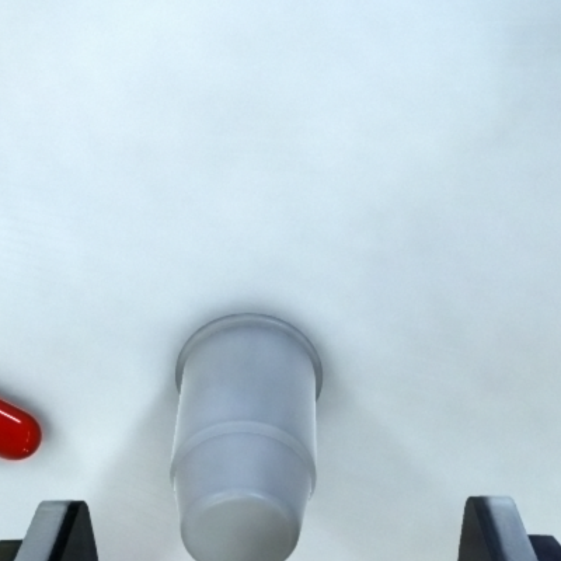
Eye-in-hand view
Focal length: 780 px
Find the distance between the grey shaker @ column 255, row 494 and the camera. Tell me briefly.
That's 17.9 cm.
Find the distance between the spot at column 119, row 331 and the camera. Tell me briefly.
That's 24.1 cm.
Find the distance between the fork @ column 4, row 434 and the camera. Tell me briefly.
That's 24.4 cm.
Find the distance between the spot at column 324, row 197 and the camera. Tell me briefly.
That's 22.1 cm.
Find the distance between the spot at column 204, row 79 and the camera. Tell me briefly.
That's 20.7 cm.
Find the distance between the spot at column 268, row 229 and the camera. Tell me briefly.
That's 22.6 cm.
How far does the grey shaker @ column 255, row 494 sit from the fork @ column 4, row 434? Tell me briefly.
Looks like 10.4 cm.
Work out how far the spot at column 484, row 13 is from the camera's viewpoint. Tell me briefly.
Close to 19.9 cm.
